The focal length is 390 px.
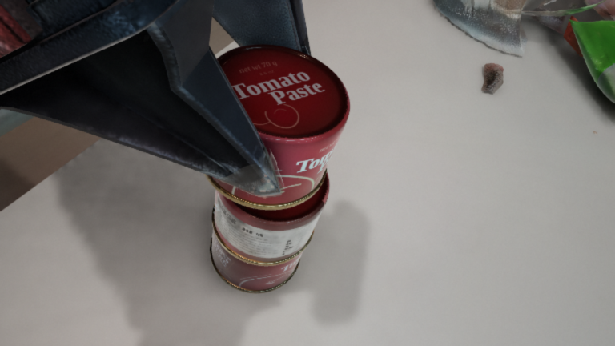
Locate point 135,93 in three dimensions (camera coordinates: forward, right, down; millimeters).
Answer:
(107, -47, -22)

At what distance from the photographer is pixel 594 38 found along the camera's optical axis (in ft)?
1.41

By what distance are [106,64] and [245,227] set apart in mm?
90

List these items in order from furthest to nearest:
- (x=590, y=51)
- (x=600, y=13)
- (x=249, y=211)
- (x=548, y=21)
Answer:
(x=548, y=21) → (x=600, y=13) → (x=590, y=51) → (x=249, y=211)

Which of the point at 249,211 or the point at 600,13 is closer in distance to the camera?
the point at 249,211

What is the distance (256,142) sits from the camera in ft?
0.38

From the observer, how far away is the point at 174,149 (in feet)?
0.39

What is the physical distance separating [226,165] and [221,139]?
0.01 meters

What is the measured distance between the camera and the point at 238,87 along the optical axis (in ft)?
0.44

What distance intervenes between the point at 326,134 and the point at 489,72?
0.35 metres

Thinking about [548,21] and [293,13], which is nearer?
[293,13]

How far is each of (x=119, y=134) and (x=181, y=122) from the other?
1.7cm

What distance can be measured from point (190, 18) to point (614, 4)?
572mm

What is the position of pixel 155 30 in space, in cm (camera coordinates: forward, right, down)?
(6.2, -2.4, -2.3)

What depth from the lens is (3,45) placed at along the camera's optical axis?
0.06 meters

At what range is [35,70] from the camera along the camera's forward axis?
0.226 feet

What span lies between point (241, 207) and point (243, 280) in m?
0.06

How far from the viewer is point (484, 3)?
44.4 cm

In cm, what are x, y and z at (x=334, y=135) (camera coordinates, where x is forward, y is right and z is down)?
(13.3, 0.9, -1.3)

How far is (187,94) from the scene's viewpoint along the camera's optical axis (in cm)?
8.6

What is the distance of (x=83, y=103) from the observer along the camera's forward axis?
0.10 m

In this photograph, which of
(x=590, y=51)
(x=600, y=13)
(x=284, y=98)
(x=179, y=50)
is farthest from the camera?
(x=600, y=13)

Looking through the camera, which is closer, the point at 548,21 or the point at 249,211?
the point at 249,211
